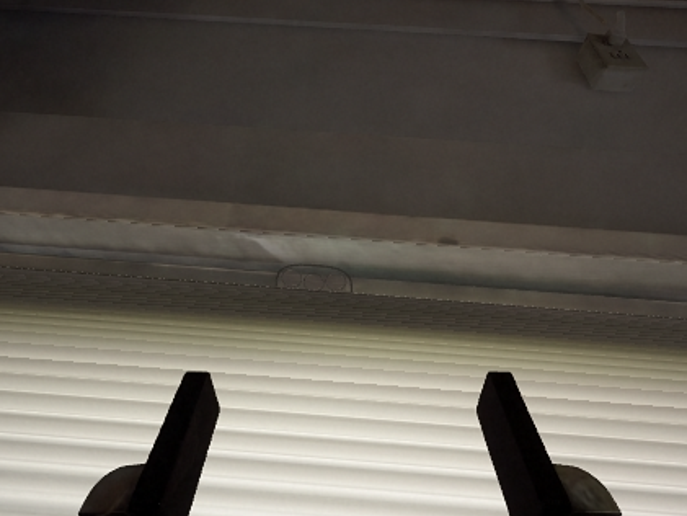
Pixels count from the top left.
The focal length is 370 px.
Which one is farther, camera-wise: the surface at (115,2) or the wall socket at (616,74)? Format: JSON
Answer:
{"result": "surface at (115,2)"}
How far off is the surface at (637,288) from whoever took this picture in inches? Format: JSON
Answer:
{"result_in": 10.9}
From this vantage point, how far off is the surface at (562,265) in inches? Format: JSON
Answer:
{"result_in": 10.4}
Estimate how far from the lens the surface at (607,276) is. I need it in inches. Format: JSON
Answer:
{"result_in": 10.6}
